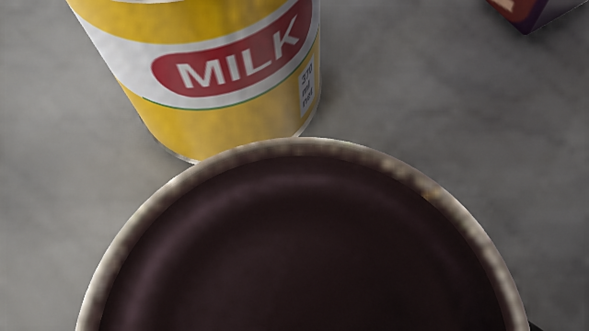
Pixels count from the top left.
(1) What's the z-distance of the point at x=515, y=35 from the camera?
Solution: 20.0 cm
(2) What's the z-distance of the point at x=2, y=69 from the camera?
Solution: 20.4 cm
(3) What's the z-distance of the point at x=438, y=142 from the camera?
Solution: 18.0 cm
